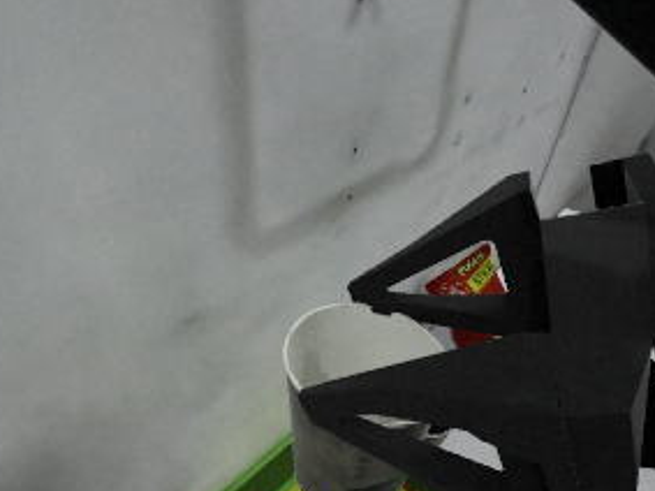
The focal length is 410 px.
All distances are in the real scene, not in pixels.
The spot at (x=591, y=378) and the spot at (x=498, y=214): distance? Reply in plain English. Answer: That's roughly 3.2 inches.
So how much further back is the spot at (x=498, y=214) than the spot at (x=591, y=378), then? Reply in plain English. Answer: Just about 2.8 inches.
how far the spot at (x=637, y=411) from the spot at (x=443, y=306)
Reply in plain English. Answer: That's roughly 4.0 inches.
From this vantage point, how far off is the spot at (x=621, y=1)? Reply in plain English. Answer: Approximately 3.1 inches.
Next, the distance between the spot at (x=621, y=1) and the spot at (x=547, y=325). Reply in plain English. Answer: roughly 5.0 inches
